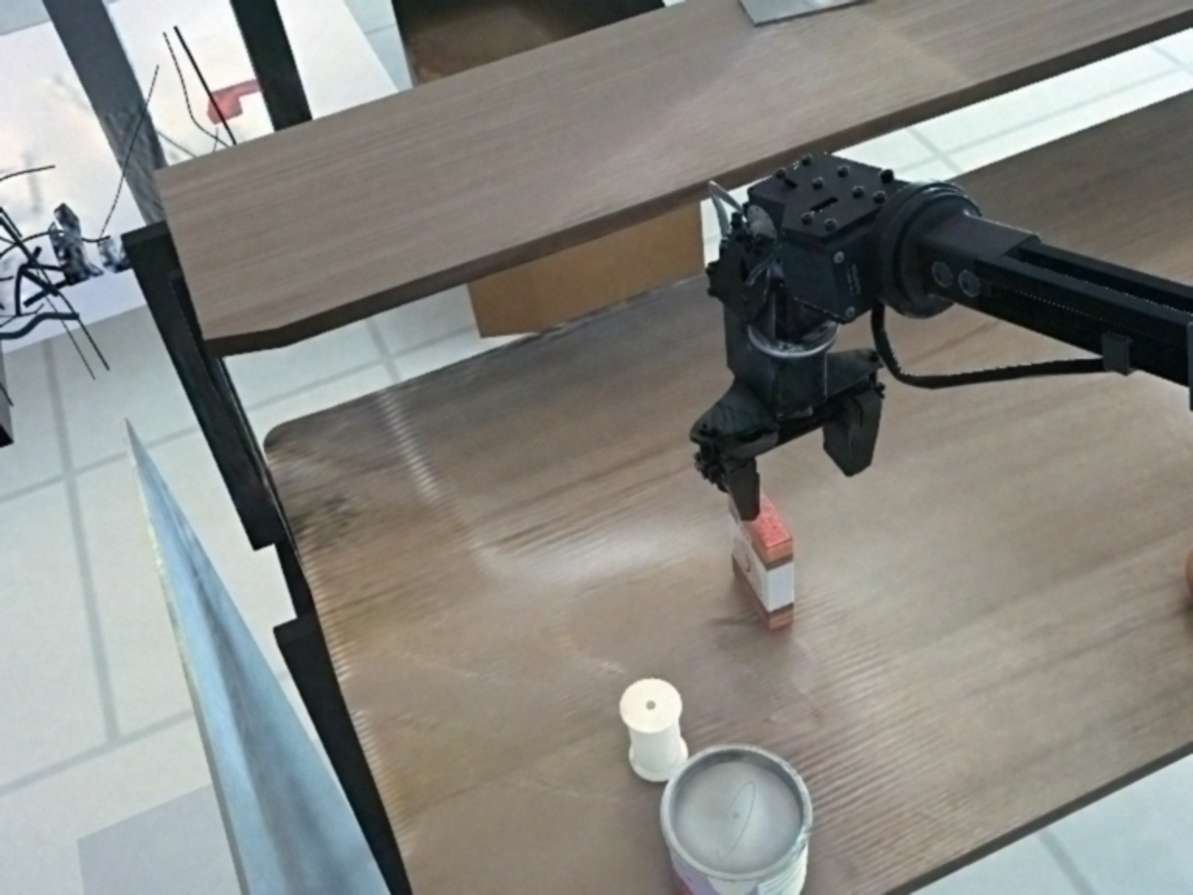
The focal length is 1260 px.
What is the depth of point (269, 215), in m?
0.782
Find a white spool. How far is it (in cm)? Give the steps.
Pixel: (651, 701)
Edges: (629, 733), (678, 727)
Size in pixels = √((678 - 629)² + (733 - 727)²) = 49 px
True size ≈ 2.5 cm
Depth = focal length · true size / size in pixels = 1260 · 2.5 / 49 = 64.3 cm
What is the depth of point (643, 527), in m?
0.759
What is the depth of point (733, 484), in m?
0.597
